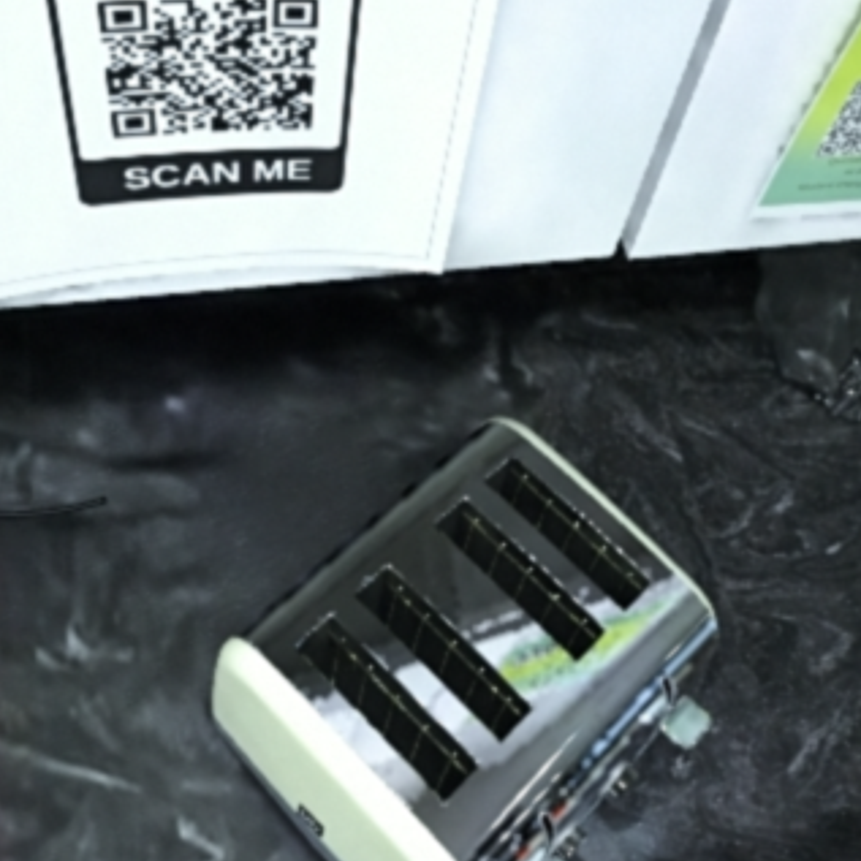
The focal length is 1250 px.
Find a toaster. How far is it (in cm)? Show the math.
Location: (449, 699)
Endpoints: (314, 847), (657, 547)
Size in the image = sqrt((657 - 314)**2 + (847 - 547)**2) = 456 px
Actual size ~ 30.5 cm
Depth = focal length * actual size / size in the image = 1250 * 30.5 / 456 = 83.6 cm
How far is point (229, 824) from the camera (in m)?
0.870
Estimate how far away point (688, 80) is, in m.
0.547
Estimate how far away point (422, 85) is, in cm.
48.4
